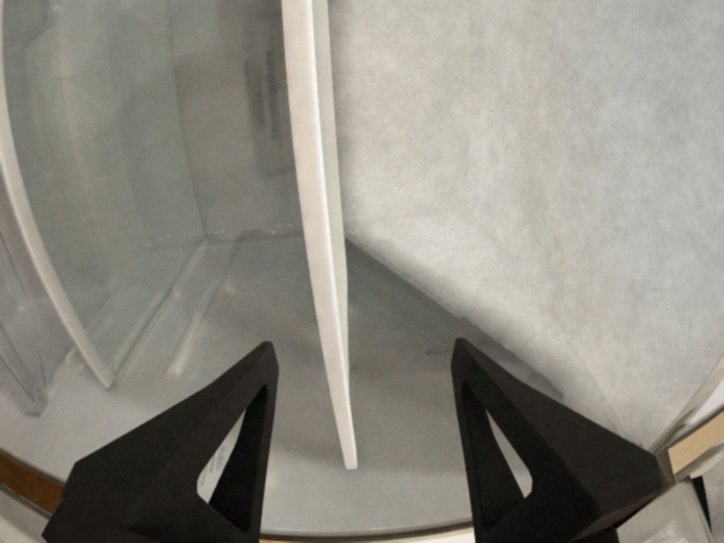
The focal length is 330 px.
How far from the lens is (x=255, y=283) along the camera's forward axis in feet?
1.30

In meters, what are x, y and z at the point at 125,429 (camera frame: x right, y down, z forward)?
(-0.204, 0.136, 0.207)

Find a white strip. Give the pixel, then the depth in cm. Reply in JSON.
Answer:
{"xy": [314, 104], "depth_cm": 8.3}

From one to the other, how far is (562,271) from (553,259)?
18 millimetres

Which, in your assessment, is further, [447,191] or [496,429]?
[447,191]

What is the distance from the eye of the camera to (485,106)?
40.6 cm

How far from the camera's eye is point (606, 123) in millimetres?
187

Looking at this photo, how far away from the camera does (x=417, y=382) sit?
256 millimetres

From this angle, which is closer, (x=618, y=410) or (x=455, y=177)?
(x=618, y=410)

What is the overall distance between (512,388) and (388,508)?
0.518 feet

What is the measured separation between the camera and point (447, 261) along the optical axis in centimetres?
41.9

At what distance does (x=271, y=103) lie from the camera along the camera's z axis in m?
0.41

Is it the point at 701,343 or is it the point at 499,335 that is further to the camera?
the point at 499,335

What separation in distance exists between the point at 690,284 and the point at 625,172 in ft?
0.32

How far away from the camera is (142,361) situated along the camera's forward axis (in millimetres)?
278

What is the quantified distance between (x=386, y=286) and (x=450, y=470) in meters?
0.23

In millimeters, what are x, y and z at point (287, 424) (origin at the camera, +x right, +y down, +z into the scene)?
(-56, 117, 225)

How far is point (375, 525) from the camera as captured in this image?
15.8cm
